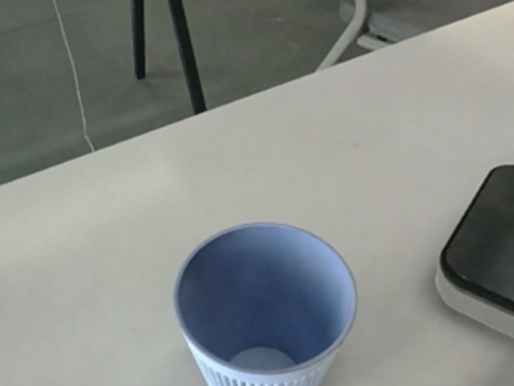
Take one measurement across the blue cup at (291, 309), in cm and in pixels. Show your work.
Actual size ≈ 7.9 cm
Endpoints: (195, 357), (354, 278)
Apparent size = sqrt((354 - 195)^2 + (357 - 278)^2) = 178 px
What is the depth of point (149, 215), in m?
0.39
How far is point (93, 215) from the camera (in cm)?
38.8
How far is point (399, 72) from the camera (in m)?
0.53
